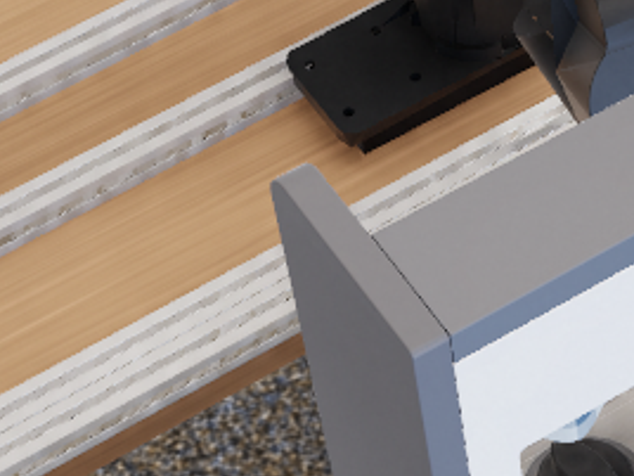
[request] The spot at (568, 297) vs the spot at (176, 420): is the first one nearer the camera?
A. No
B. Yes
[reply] B
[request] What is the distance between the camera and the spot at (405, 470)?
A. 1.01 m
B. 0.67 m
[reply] B
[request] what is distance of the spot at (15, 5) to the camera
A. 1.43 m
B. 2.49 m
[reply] A
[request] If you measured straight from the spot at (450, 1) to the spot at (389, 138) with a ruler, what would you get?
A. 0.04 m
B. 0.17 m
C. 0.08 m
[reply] C
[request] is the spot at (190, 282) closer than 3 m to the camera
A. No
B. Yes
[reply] B
